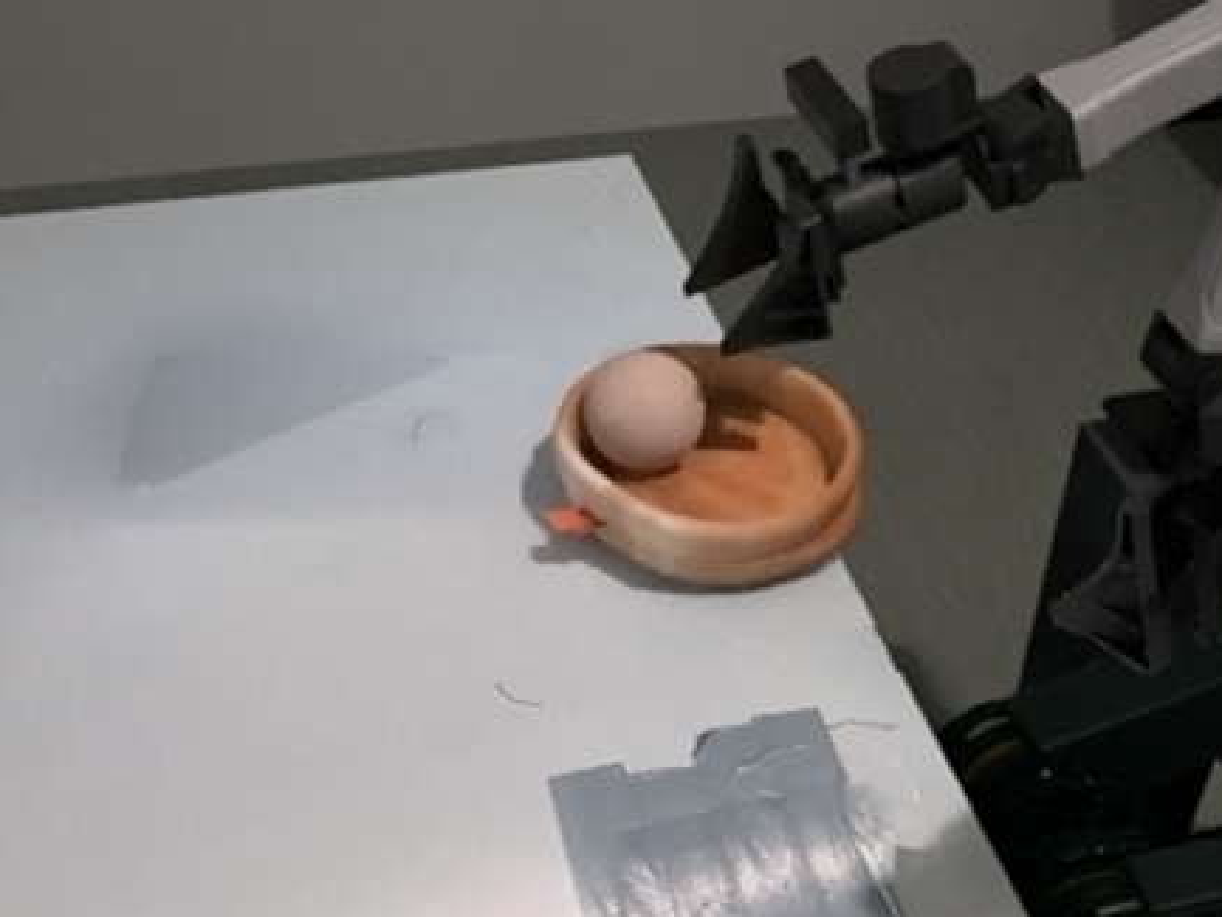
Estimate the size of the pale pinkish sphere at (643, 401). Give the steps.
Actual span ≈ 8.5 cm
Opposite edges: (643, 353), (643, 471)
Span in pixels = 471 − 353 = 118 px
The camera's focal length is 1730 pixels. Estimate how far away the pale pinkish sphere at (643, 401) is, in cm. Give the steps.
Distance from the camera = focal length × actual span / span in pixels = 1730 × 8.5 / 118 = 124.6 cm
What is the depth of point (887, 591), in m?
2.42
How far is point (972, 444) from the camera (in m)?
2.67
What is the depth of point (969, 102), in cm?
119.4
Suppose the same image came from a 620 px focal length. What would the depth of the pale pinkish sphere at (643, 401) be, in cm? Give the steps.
Distance from the camera = focal length × actual span / span in pixels = 620 × 8.5 / 118 = 44.7 cm
